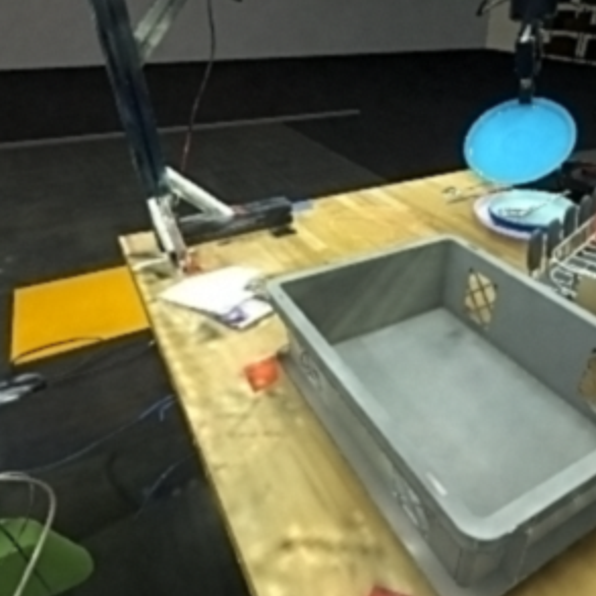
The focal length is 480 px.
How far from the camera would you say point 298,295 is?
61.5cm

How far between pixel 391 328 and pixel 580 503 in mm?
354

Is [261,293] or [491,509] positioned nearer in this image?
[491,509]

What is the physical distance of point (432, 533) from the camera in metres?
0.38

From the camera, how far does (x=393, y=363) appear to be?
62.8 cm

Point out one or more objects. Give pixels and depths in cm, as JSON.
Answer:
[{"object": "white paper", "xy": [216, 295], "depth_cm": 78.5}, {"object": "blue plate", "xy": [529, 135], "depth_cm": 75.4}, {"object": "grey plastic bin", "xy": [495, 440], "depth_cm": 49.9}]

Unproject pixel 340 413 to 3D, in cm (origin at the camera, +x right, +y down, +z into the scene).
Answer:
(4.8, 12.7, 51.8)

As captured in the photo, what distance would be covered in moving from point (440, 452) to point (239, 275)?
474 mm

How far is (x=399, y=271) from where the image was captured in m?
0.66

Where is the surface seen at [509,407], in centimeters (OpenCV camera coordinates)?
(25.4, 13.3, 53.7)

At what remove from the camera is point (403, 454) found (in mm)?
357

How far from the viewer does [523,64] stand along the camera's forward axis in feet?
2.40

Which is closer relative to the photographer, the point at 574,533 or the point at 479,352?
the point at 574,533

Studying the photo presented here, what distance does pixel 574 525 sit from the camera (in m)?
0.39

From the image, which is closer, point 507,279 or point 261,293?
point 507,279

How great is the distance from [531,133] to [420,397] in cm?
49.6

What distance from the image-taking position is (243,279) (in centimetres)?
82.6

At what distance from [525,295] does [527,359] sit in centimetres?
8.5
